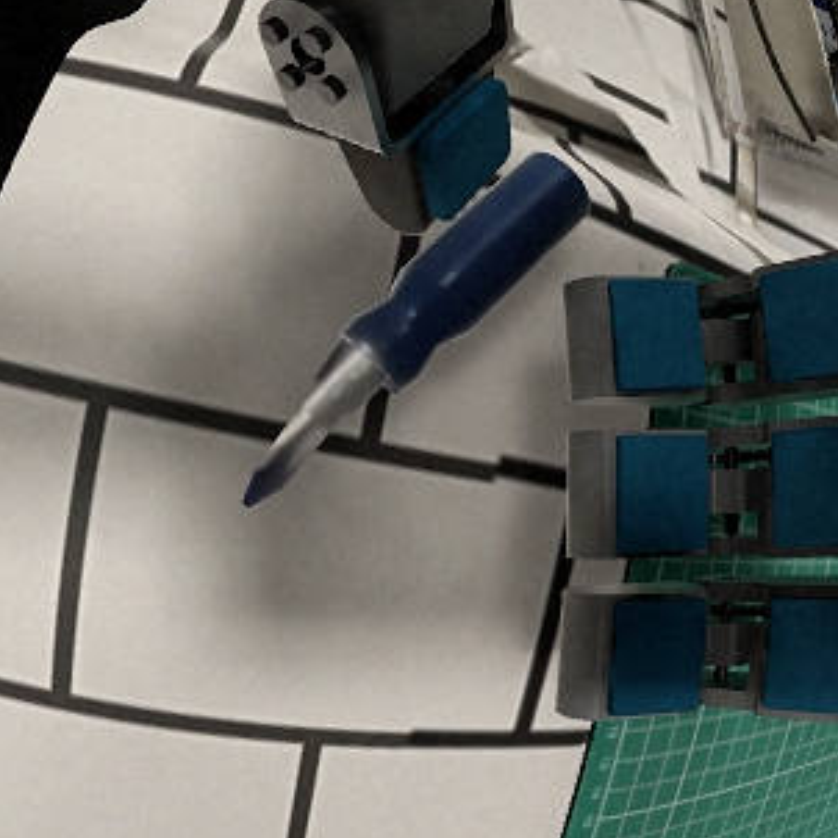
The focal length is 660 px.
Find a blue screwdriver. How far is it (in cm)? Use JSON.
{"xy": [506, 253], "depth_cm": 13.0}
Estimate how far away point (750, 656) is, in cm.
11.0
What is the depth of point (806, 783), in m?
0.187
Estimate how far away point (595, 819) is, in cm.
15.4
